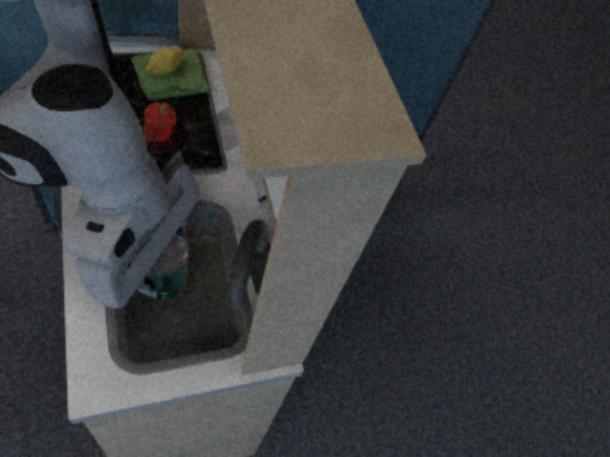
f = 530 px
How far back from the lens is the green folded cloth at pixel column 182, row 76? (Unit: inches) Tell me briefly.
It's 35.6 inches away.

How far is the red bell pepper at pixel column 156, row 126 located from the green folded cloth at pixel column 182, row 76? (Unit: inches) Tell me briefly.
Around 5.8 inches.

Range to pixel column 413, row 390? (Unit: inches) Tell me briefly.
Pixel column 413, row 390 sits about 53.9 inches away.

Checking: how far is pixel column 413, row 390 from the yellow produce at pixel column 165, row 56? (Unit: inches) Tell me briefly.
Estimated: 39.3 inches.

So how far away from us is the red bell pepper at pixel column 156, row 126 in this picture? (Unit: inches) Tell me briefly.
31.6 inches from the camera.

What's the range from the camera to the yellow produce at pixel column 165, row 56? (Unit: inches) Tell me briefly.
Its depth is about 34.5 inches.

